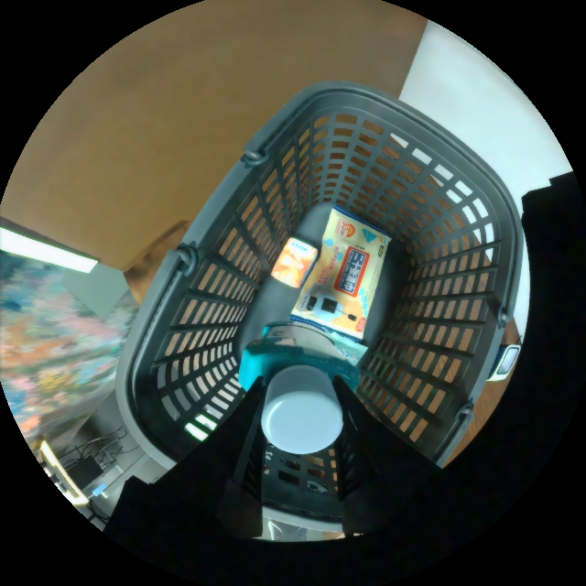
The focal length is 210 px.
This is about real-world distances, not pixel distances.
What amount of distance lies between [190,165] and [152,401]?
1.153 feet

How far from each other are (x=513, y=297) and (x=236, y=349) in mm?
411

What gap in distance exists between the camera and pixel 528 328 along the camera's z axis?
0.8 centimetres

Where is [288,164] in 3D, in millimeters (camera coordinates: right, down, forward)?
(-4, -136, 195)

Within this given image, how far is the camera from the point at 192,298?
16.4 cm

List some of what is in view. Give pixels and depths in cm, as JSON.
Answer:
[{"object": "grey plastic basket", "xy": [229, 203], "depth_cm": 14.4}]

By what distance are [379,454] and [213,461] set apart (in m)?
0.045

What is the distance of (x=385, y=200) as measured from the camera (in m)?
0.427

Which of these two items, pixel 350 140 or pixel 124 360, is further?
pixel 350 140

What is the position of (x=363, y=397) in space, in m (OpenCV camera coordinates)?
(0.111, 0.166, 0.293)

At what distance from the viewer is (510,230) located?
14.4cm

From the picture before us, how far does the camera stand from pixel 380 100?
0.148 meters

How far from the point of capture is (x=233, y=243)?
0.610 ft

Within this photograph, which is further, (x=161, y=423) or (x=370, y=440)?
(x=161, y=423)

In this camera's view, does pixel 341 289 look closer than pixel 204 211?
No

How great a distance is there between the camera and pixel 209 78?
0.156 m

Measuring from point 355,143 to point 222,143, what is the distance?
0.219 meters

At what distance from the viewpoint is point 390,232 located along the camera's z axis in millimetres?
420
